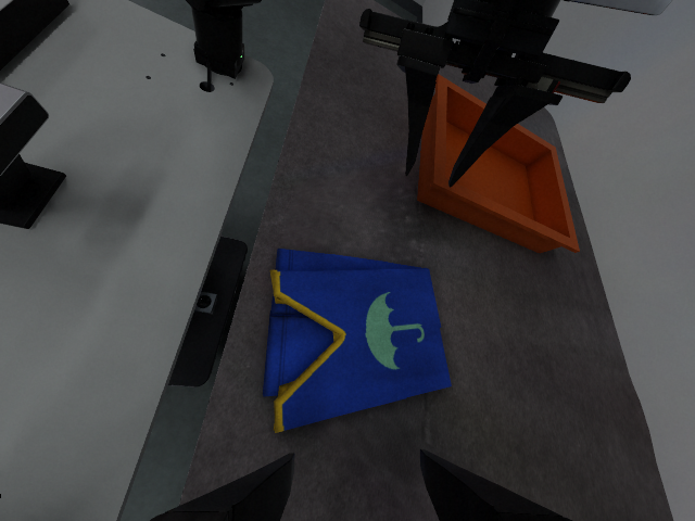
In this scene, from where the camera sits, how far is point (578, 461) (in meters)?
0.376

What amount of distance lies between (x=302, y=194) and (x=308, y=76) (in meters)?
0.249

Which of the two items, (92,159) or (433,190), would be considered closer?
(92,159)

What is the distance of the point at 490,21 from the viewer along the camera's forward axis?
5.17 inches

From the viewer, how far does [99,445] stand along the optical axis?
200 mm

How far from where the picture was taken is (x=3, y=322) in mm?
202

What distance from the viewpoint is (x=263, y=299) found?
281 millimetres

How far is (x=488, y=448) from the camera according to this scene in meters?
0.326

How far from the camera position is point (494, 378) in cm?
36.7

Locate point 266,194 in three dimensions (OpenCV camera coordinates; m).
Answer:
(-0.391, -0.317, 1.141)

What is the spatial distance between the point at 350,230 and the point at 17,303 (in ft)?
1.115

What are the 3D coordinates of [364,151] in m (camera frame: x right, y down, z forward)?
(0.030, -0.193, 0.418)

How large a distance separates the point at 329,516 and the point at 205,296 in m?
0.681

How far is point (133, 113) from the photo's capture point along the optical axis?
0.969 feet

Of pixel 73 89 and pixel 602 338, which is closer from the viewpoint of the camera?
pixel 73 89

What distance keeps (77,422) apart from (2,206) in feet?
0.676

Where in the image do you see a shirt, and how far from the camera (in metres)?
[366, 335], 0.294 metres

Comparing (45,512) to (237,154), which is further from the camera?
(237,154)
